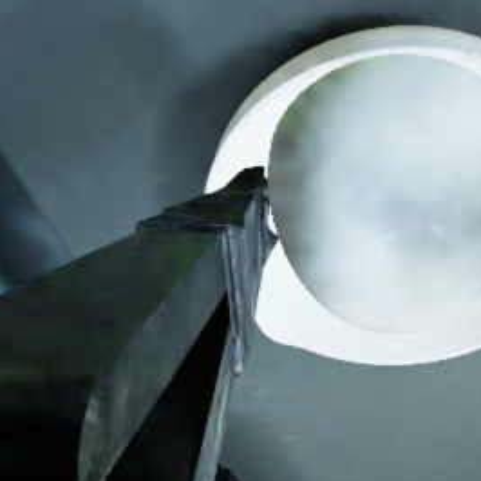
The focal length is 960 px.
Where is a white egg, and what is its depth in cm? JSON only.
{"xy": [377, 235], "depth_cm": 12.4}
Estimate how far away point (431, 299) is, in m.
0.13
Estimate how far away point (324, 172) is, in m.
0.13
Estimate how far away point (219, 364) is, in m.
0.13
